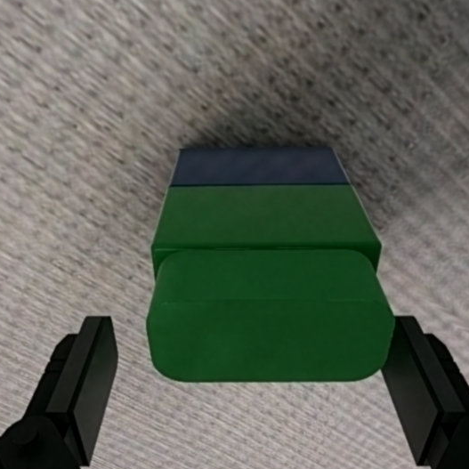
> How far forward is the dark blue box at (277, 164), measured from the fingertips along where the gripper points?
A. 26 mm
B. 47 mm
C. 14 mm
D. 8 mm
B. 47 mm
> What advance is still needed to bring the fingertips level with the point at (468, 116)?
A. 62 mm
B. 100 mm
A. 62 mm
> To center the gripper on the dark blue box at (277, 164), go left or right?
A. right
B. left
A. right
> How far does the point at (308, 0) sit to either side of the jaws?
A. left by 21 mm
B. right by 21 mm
B. right by 21 mm
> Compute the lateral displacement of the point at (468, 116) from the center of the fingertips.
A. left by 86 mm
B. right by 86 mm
B. right by 86 mm
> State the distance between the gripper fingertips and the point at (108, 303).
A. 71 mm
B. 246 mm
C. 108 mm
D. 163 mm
C. 108 mm
